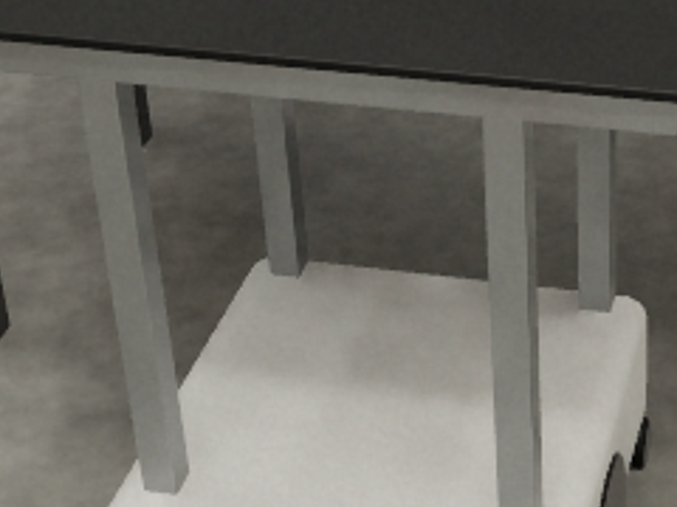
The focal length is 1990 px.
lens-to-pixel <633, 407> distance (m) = 2.41
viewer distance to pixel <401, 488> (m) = 2.19
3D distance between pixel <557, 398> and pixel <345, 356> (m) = 0.27
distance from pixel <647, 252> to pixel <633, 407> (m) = 0.59
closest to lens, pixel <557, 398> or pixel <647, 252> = pixel <557, 398>
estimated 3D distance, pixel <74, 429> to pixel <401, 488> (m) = 0.68
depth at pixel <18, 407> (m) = 2.78
